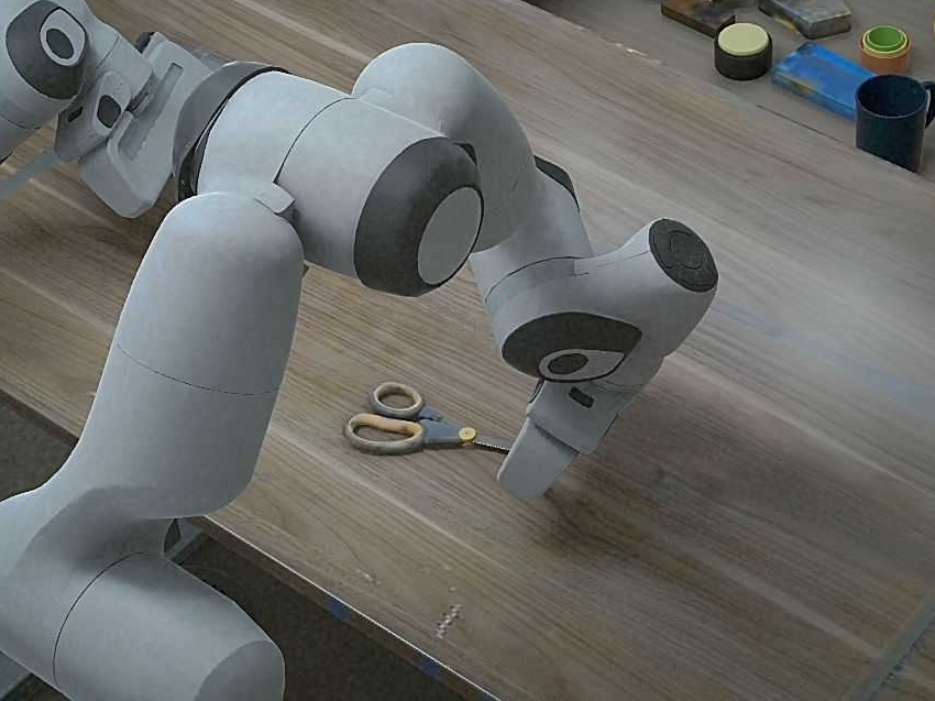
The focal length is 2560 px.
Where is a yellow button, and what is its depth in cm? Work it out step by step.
Pixel: (734, 50)
Edge pixels: (713, 52), (773, 52)
Apparent span = 773 − 713 = 60 px
Real span ≈ 6.6 cm
Depth = focal length × real span ÷ apparent span = 2560 × 6.6 ÷ 60 = 281.6 cm
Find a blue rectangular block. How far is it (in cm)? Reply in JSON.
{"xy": [832, 88], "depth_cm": 281.8}
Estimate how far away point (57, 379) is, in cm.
234.6
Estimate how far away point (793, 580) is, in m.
2.112
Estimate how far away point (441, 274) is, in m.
1.629
